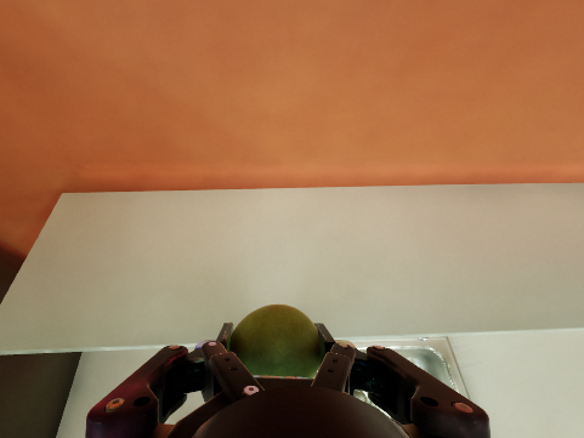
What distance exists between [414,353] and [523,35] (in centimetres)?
82.1

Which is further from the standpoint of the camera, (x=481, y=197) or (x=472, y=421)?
(x=481, y=197)

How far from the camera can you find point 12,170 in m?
0.269

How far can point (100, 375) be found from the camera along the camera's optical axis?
23.53 inches

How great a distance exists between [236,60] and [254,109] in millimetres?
49

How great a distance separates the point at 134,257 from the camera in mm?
267

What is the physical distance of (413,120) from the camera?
0.285m

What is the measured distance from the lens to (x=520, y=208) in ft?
1.243

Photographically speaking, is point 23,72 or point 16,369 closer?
point 23,72

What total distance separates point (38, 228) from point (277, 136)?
1.435 feet

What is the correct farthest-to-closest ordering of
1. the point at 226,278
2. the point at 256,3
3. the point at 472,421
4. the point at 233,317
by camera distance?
the point at 226,278
the point at 233,317
the point at 256,3
the point at 472,421

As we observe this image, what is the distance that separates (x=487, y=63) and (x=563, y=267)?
248mm

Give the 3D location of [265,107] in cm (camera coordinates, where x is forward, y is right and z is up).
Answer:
(24.7, -2.9, 10.9)

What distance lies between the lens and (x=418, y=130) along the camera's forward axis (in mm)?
297

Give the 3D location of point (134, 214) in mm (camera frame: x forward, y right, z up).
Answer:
(299, -203, 6)

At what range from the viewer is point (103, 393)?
1.906 ft

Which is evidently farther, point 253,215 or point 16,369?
point 16,369

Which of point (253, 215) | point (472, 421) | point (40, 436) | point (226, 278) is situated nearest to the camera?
point (472, 421)

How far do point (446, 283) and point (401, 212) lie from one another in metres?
0.096

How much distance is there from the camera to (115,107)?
22.3 cm

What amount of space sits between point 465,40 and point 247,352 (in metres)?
0.284

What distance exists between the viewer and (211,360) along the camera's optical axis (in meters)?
0.116

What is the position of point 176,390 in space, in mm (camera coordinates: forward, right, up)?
(124, -60, -87)
